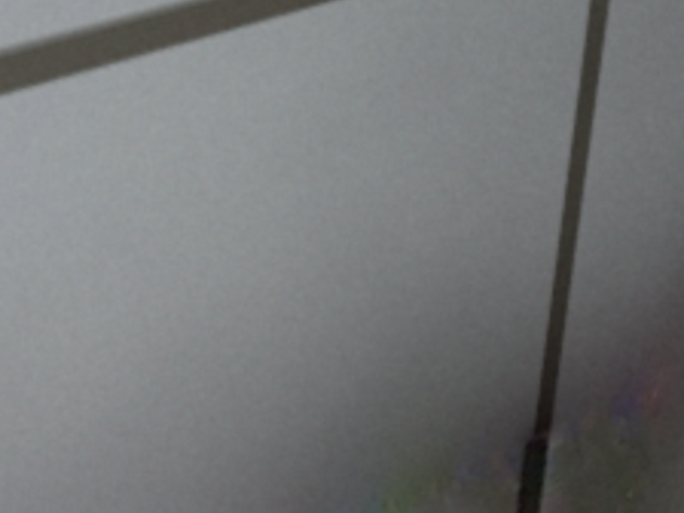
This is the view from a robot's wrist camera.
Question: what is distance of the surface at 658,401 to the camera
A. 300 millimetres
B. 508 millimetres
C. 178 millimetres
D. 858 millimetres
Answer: A

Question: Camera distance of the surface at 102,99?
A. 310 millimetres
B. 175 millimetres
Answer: B

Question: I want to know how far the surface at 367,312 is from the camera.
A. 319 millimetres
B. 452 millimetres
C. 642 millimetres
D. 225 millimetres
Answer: D

